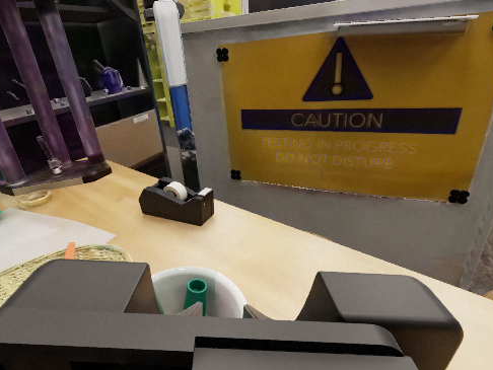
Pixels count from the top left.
- How far are the pincers' tips from the black tape dispenser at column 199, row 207, in metres? A rough figure will do. Number only.
= 0.31
- Is the surface at column 191, row 276 on the gripper's right or left side?
= left
- Please estimate the fingertips' distance from the surface at column 209, row 261. Answer in metres. A rough figure will do. Number only.
= 0.25
